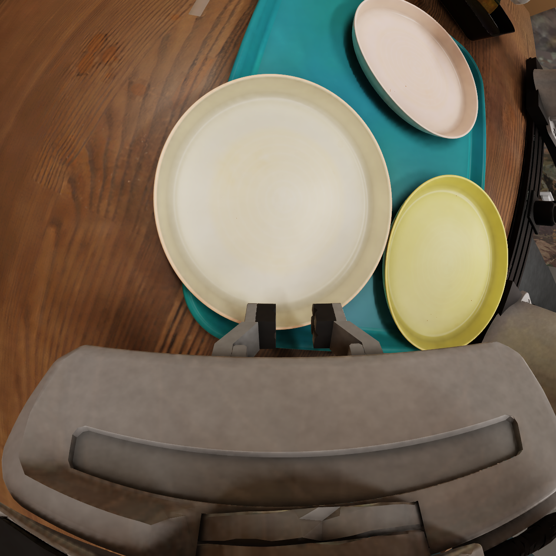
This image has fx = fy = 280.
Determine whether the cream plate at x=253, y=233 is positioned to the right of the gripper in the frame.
No
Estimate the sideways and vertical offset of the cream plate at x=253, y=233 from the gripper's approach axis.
Left by 25 mm, up by 20 mm
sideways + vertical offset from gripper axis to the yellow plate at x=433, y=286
Right by 153 mm, down by 47 mm
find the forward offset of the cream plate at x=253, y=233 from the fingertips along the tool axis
Roughly 66 mm
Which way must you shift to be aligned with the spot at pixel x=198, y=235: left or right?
Left
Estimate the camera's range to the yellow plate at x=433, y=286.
Roughly 260 mm
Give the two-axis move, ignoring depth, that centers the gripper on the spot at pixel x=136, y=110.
Left by 117 mm, up by 116 mm
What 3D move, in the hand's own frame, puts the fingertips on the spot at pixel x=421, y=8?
Right by 188 mm, up by 301 mm, forward by 255 mm
